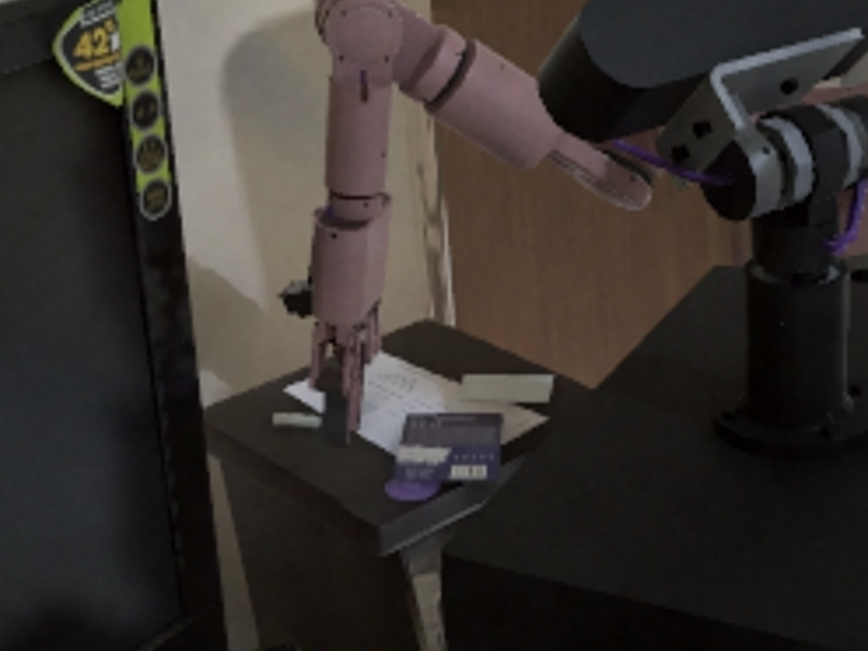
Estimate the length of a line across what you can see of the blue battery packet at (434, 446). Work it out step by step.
Real size ≈ 8.6 cm
Endpoints: (399, 446), (500, 446)
Size in the image = 500 - 399 = 101 px
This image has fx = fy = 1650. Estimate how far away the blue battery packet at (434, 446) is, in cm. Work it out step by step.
Distance from the camera = focal length * real size / size in the image = 1650 * 8.6 / 101 = 140.5 cm
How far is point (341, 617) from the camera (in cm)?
148.7
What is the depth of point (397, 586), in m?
1.378
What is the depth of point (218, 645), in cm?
147.2
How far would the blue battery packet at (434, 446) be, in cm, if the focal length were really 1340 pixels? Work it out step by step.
Distance from the camera = focal length * real size / size in the image = 1340 * 8.6 / 101 = 114.1 cm
